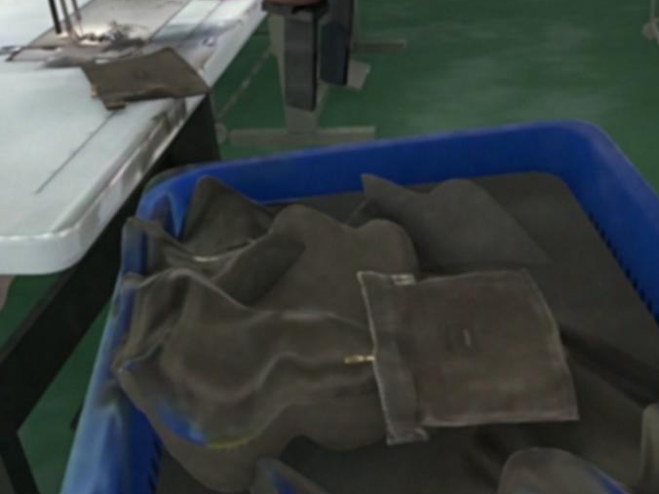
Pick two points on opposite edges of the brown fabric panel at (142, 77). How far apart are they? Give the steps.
Physical span: about 13.0 cm
Edges: (90, 86), (194, 69)
Span in pixels = sqrt((194 - 90)^2 + (86 - 69)^2) = 105 px
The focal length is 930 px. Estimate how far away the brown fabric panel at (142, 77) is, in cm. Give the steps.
Distance = focal length * physical span / span in pixels = 930 * 13.0 / 105 = 115.1 cm
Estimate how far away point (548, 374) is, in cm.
64.9
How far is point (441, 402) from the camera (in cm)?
62.7
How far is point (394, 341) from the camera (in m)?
0.682
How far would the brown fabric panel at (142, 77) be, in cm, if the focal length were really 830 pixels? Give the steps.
Distance = focal length * physical span / span in pixels = 830 * 13.0 / 105 = 102.8 cm
